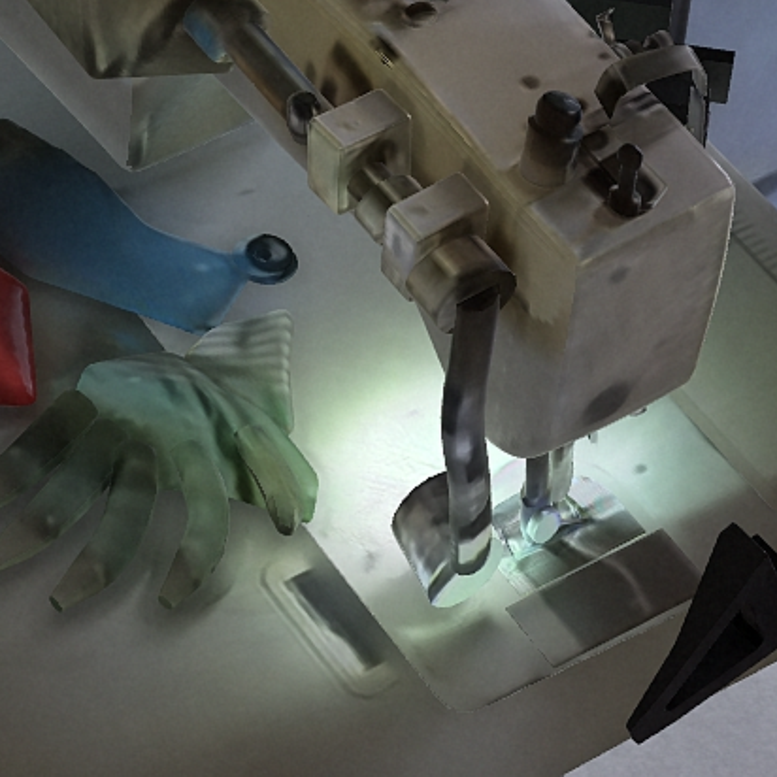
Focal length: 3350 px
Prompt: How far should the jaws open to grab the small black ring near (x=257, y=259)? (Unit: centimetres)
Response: 3

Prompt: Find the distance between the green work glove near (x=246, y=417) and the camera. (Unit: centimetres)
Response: 142

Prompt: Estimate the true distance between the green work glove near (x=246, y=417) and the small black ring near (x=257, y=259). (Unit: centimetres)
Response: 11

